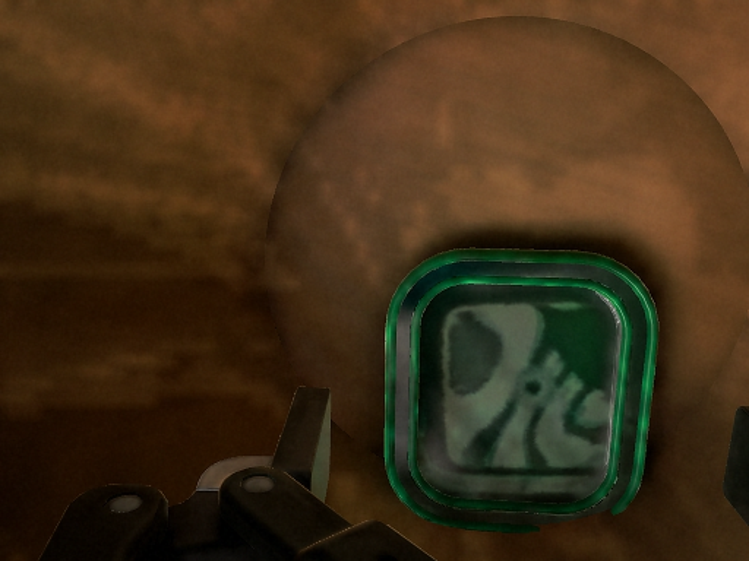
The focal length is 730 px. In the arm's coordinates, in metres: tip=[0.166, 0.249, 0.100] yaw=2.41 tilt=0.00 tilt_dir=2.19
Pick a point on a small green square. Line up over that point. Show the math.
Small green square: at (531, 344)
Going straight down, the gripper lands at: (490, 340)
Gap right in the picture ≈ 0.013 m
Gap up in the picture ≈ -0.001 m
Picture right, in the arm's axes = (cos(yaw), sin(yaw)) = (cos(2.41), sin(2.41)) = (-0.744, 0.668)
Picture up, in the arm's axes = (-sin(yaw), cos(yaw)) = (-0.668, -0.744)
Move = gap right · picture right + gap up · picture up = 0.013 · (-0.744, 0.668) + (-0.001) · (-0.668, -0.744) = (-0.009, 0.009) m
Goal = tip + move = (0.166, 0.249) + (-0.009, 0.009) = (0.157, 0.258) m
Distance to move = √((-0.009)² + 0.009²) = 0.013 m
Lined up before moving (within 0.02 m)? 0.013 < 0.02, so yes
